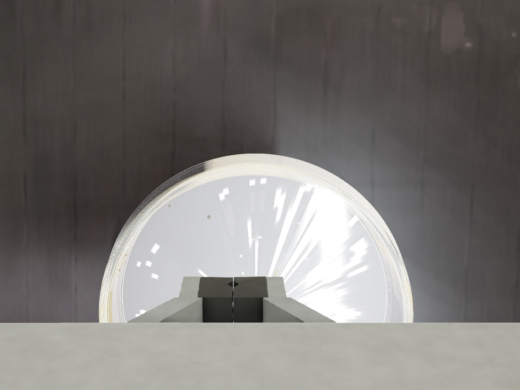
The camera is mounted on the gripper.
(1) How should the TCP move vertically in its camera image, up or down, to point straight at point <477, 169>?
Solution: up
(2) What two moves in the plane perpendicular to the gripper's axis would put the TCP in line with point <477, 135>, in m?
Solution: right 0.077 meters and up 0.046 meters
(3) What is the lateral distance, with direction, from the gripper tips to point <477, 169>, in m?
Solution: right 0.078 meters
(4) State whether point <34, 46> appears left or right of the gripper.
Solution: left
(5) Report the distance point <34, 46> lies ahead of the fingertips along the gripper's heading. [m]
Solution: ~0.023 meters
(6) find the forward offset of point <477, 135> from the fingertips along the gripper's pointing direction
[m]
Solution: ~0.019 meters
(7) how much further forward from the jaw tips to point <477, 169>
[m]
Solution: ~0.018 meters
